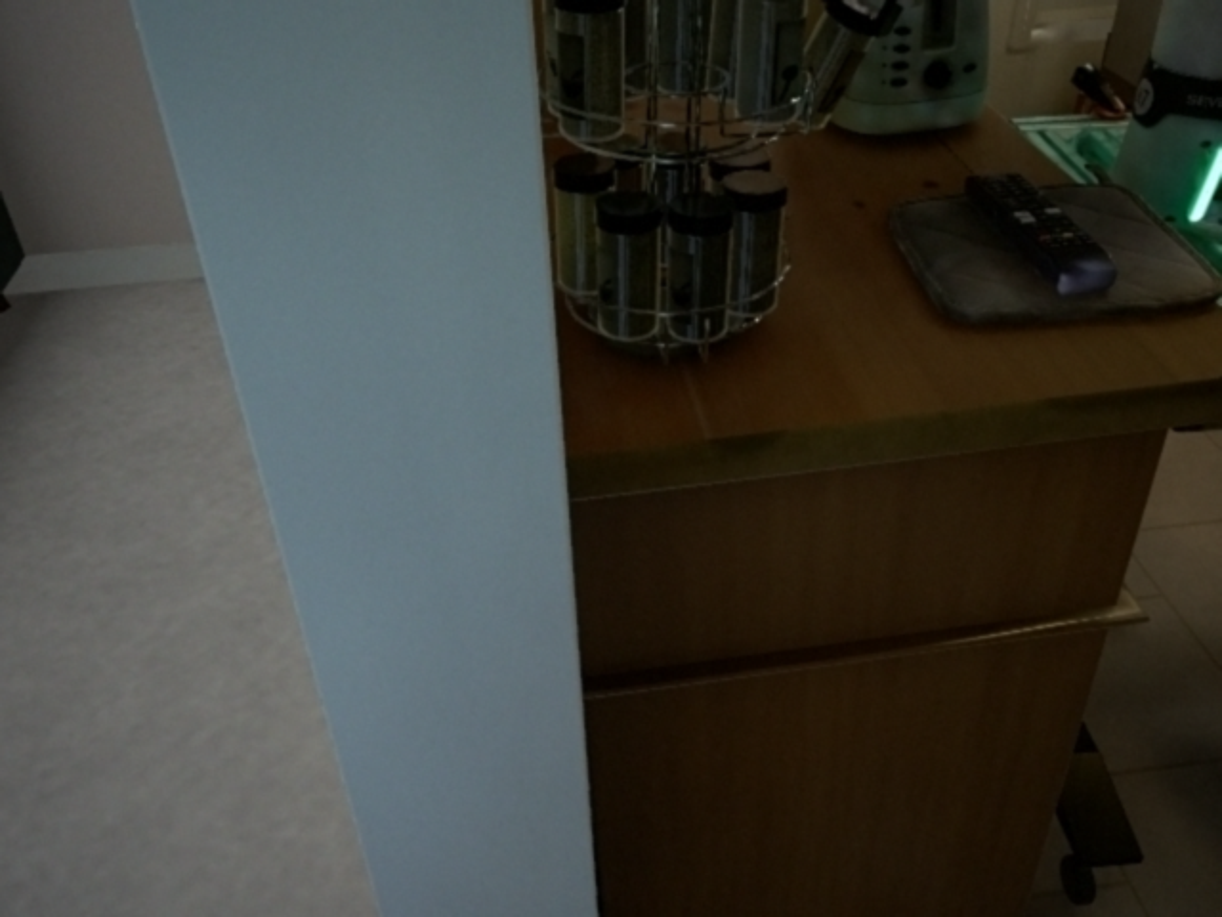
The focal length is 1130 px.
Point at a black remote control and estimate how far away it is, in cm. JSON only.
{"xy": [1028, 224], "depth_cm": 85.0}
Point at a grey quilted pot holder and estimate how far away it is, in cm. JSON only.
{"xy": [984, 291], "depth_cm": 81.8}
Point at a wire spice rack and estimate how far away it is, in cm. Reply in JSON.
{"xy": [655, 123], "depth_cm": 66.3}
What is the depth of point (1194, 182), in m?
1.089
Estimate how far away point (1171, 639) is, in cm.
175.1
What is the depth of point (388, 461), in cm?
53.0
